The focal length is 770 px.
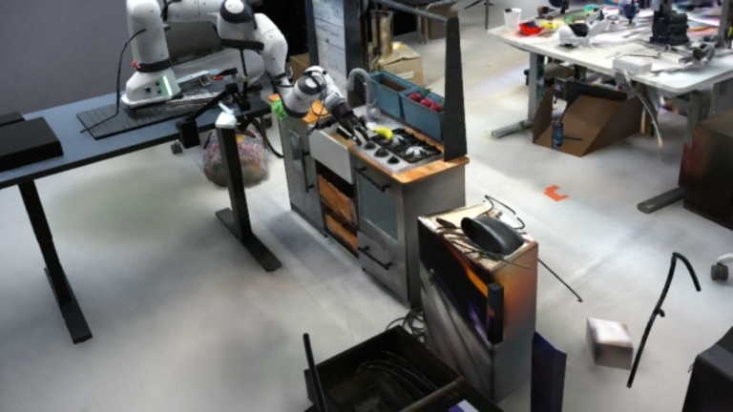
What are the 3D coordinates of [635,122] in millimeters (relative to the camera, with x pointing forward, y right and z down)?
(4119, 1444, -449)

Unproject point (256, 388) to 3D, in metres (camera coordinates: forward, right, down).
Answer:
(2.621, -0.377, 0.625)

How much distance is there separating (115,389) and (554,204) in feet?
6.771

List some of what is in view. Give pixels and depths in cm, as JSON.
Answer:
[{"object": "oven drawer", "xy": [381, 269], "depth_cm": 302.1}, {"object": "toy stove", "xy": [410, 158], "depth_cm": 275.2}, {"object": "grey tap faucet", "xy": [367, 79], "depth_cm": 304.6}]

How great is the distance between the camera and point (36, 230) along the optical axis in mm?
2931

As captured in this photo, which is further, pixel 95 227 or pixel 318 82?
pixel 95 227

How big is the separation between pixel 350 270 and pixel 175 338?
763mm

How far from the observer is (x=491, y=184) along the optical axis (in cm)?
378.2

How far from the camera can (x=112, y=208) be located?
3.886 metres

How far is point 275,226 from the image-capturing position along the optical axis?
141.30 inches

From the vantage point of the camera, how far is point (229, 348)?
9.260 feet

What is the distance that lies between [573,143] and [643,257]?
1047mm

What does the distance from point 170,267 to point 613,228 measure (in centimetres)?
193.7

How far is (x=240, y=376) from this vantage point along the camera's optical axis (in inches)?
105.63

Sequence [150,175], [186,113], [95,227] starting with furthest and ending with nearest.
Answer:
1. [150,175]
2. [95,227]
3. [186,113]

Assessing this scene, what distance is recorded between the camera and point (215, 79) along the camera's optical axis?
3.229 m

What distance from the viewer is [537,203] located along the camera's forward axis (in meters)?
3.579

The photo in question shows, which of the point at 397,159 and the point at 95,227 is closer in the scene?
the point at 397,159
